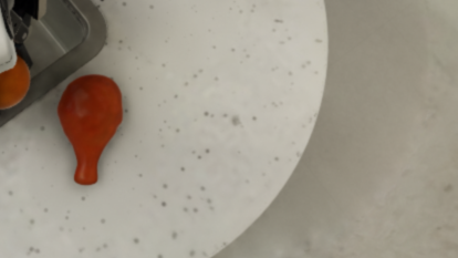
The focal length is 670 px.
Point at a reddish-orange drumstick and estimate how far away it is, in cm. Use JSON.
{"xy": [84, 107], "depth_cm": 45.5}
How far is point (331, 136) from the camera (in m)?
1.119
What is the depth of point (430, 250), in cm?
108.2
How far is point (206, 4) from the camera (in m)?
0.528
